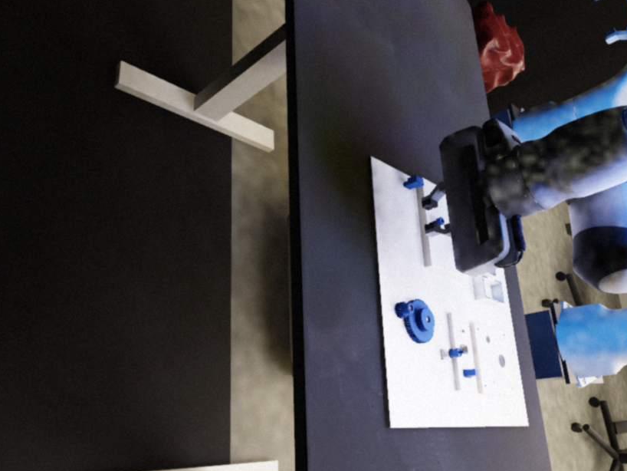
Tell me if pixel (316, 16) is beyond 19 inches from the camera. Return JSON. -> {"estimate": true}
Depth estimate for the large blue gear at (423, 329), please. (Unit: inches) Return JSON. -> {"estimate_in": 29.0}
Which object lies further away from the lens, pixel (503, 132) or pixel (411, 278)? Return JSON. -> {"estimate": "pixel (411, 278)"}
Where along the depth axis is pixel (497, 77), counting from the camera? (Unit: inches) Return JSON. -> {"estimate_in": 72.7}
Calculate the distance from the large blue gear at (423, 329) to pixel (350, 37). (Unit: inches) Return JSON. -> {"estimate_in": 18.8}
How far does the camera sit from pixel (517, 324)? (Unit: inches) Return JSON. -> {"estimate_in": 39.4}
